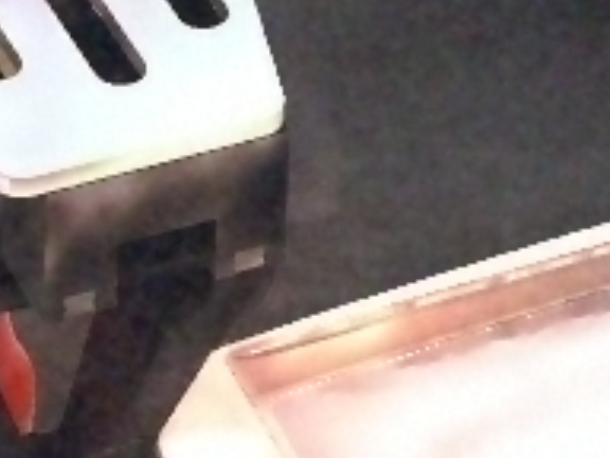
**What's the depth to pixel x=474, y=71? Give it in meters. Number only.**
1.31

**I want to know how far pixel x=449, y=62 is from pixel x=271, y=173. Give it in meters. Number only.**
0.24

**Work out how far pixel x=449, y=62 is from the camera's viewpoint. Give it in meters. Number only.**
1.31

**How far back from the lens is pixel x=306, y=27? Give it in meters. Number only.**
1.32

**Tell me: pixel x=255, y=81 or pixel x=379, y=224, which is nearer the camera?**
pixel x=255, y=81

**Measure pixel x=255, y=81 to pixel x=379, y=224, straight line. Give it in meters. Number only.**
0.21

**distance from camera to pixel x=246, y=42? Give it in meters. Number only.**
1.08

